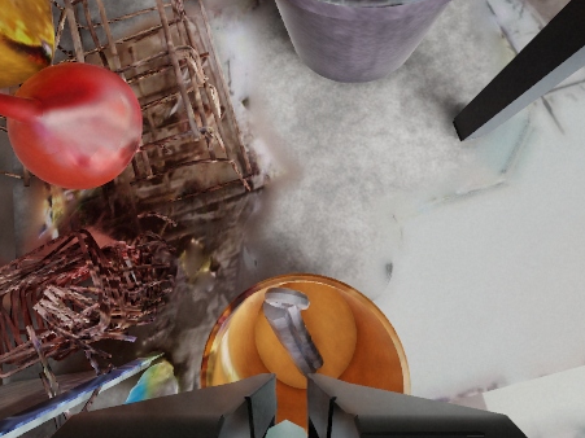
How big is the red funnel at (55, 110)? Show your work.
Physical size ~ 13.6 cm
Opposite edges: (43, 68), (79, 188)
Size in pixels = sqrt((79 - 43)**2 + (188 - 68)**2) = 125 px
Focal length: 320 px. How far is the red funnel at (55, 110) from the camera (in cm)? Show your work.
Distance from the camera = focal length * physical size / size in pixels = 320 * 13.6 / 125 = 34.8 cm
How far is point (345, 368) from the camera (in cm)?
48.8
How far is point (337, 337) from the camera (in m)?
0.50
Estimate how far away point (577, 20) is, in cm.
29.0
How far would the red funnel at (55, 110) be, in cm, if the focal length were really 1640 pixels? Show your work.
Distance from the camera = focal length * physical size / size in pixels = 1640 * 13.6 / 125 = 178.4 cm
